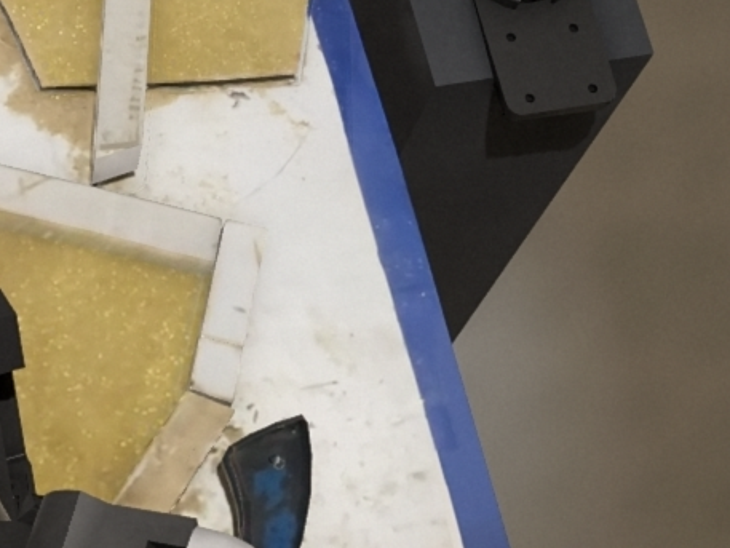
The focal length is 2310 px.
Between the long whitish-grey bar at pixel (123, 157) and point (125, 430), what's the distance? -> Around 0.5 feet
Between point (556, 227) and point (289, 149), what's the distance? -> Around 2.6 feet
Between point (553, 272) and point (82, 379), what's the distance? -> Around 2.9 feet
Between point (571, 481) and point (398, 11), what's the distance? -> Around 2.3 feet
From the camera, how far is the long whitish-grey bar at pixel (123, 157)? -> Around 4.1 feet
